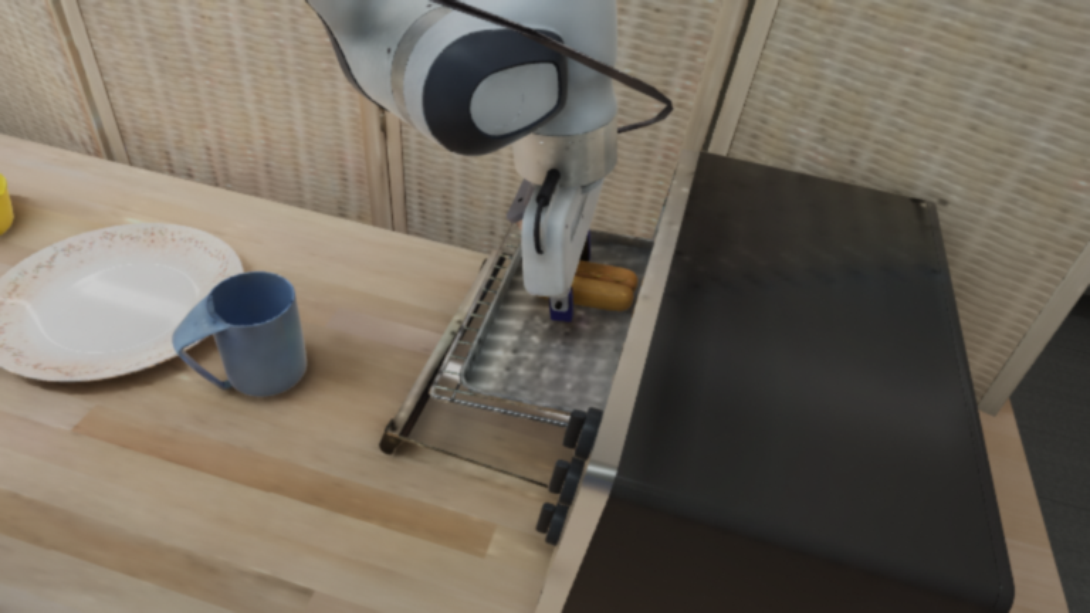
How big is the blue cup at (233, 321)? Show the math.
True span: about 11.4 cm
Opposite edges: (226, 278), (247, 394)
Span in the image = sqrt((247 - 226)^2 + (394 - 278)^2) = 118 px
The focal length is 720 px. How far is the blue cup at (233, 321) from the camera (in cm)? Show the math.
Distance = focal length * true span / span in the image = 720 * 11.4 / 118 = 69.6 cm
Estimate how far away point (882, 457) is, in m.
0.452
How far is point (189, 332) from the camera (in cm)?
65.0
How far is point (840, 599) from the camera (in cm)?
42.9
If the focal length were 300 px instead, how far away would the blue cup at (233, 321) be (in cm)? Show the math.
Distance = focal length * true span / span in the image = 300 * 11.4 / 118 = 29.0 cm
